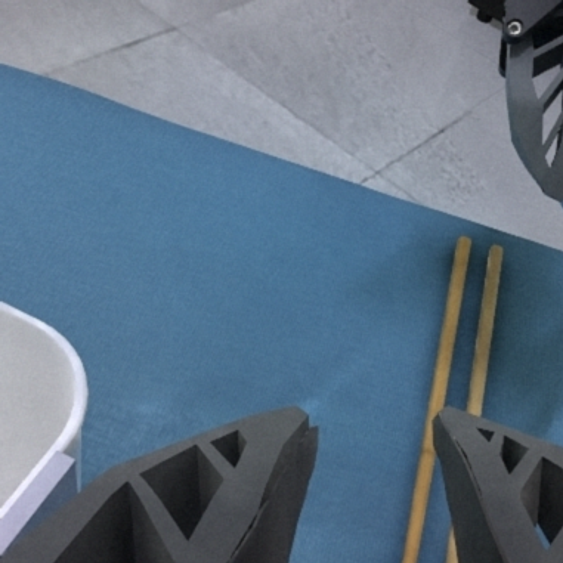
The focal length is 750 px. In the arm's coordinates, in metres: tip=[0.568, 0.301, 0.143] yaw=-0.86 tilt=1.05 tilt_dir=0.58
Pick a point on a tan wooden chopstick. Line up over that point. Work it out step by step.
Tan wooden chopstick: at (449, 342)
Going straight down, the gripper lands: below the image
Error right in the image: about 0.075 m
Error up in the image: about 0.164 m
Image right, in the arm's axes = (cos(yaw), sin(yaw)) = (cos(-0.86), sin(-0.86)) = (0.652, -0.758)
Image up, in the arm's axes = (-sin(yaw), cos(yaw)) = (0.758, 0.652)
Move = error right * image right + error up * image up = 0.075 * (0.652, -0.758) + 0.164 * (0.758, 0.652) = (0.173, 0.050) m
Goal = tip + move = (0.568, 0.301) + (0.173, 0.050) = (0.741, 0.351) m
Length of the move = sqrt(0.173^2 + 0.050^2) = 0.180 m
Lined up to begin with (within 0.02 m)? 0.180 >= 0.02, so no
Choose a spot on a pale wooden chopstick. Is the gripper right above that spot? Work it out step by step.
Pale wooden chopstick: at (486, 299)
Going straight down, the gripper lands: below the image
Error right in the image: about 0.097 m
Error up in the image: about 0.197 m
Image right, in the arm's axes = (cos(yaw), sin(yaw)) = (cos(-0.86), sin(-0.86)) = (0.652, -0.758)
Image up, in the arm's axes = (-sin(yaw), cos(yaw)) = (0.758, 0.652)
Move = error right * image right + error up * image up = 0.097 * (0.652, -0.758) + 0.197 * (0.758, 0.652) = (0.213, 0.055) m
Goal = tip + move = (0.568, 0.301) + (0.213, 0.055) = (0.781, 0.356) m
Length of the move = sqrt(0.213^2 + 0.055^2) = 0.220 m
Lined up (within 0.02 m)? 0.220 >= 0.02, so no
